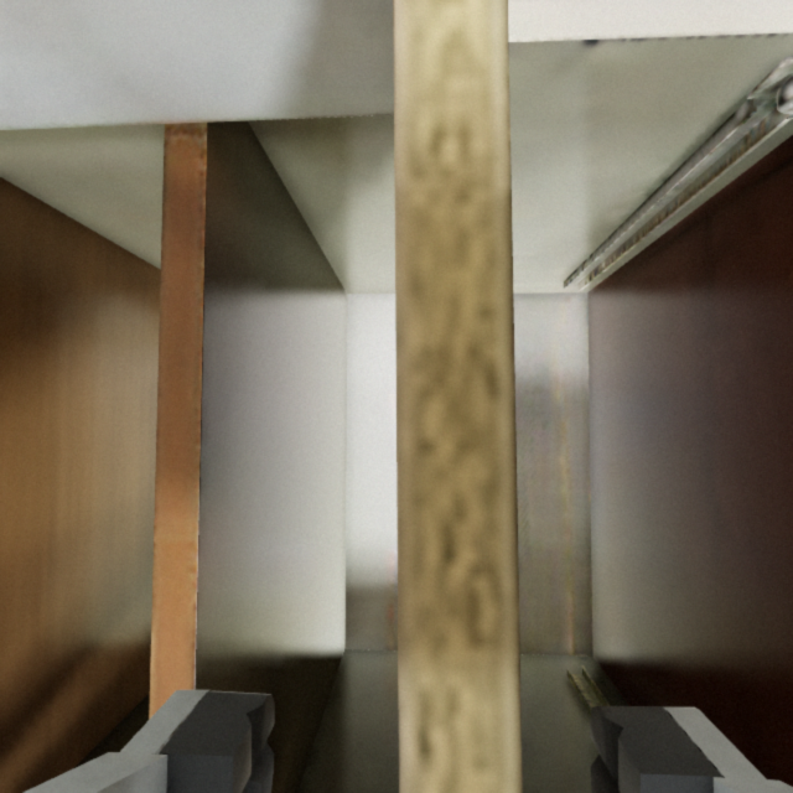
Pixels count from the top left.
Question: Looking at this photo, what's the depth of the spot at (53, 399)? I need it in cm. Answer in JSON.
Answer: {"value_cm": 29.9}

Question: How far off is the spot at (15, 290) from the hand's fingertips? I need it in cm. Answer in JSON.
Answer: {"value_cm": 30.8}

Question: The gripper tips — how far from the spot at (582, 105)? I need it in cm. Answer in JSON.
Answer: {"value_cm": 22.2}

